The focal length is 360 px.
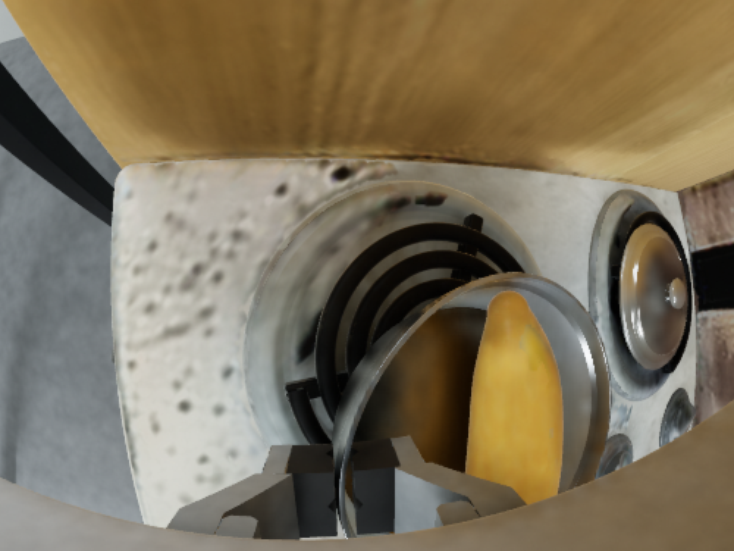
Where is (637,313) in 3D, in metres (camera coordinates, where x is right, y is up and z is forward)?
(0.139, -0.022, 0.151)

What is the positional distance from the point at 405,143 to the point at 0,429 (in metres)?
1.147

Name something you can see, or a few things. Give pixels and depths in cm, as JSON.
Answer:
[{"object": "silver pot cover", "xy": [648, 307], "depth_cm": 15.1}]

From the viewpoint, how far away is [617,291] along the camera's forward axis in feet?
0.557

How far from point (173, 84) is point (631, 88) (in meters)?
0.138

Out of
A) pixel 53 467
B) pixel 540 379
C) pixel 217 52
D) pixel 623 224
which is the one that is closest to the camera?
pixel 217 52

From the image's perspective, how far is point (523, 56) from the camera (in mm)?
76

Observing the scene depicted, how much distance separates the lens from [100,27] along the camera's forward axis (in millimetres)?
46

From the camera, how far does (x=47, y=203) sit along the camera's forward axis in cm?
65.2

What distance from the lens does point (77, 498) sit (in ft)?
1.943

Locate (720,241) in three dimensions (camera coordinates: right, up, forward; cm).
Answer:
(27.4, 1.7, 18.7)

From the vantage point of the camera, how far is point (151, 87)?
0.231 feet

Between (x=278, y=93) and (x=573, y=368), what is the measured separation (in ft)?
0.417

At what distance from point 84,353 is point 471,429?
899mm

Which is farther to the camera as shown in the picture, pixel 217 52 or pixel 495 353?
pixel 495 353

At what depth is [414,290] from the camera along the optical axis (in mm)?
118

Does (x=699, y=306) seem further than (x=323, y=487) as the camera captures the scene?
Yes

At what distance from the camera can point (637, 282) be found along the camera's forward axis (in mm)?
152
